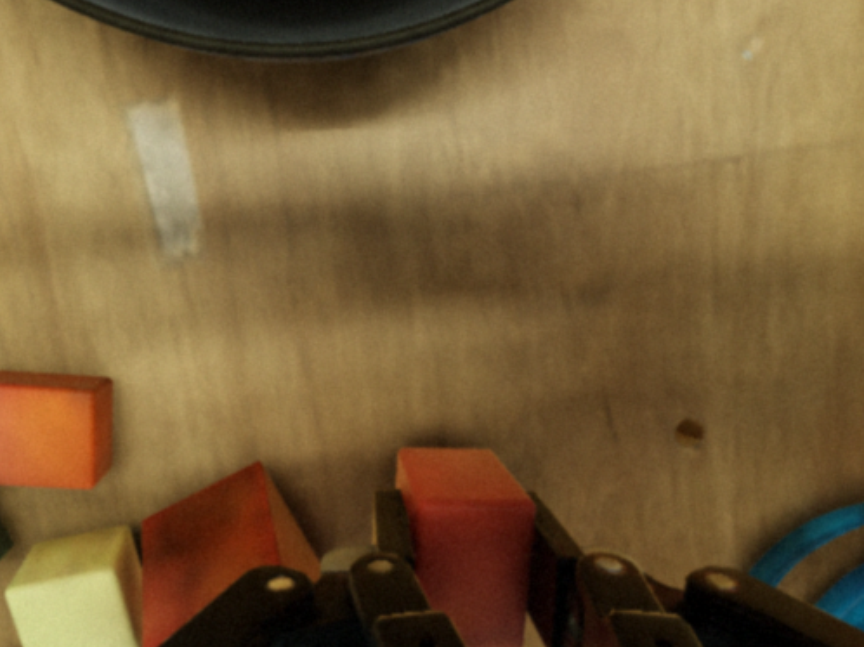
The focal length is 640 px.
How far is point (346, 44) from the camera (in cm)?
10.8
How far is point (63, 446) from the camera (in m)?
0.169
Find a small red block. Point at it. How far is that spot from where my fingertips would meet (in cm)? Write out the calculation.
Where the fingertips would meet: at (453, 527), depth ≈ 16.6 cm
Small red block: at (28, 424), depth ≈ 16.8 cm
Forward = object depth − fingertip depth = 16.8 − 16.6 = 0.2 cm
Right of the fingertips ≈ -11.1 cm
Down from the fingertips ≈ -2.7 cm
Straight-line distance = √(forward² + right² + down²) = √(0.2² + (-11.1)² + (-2.7)²) = 11.4 cm
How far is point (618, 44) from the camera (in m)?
0.175
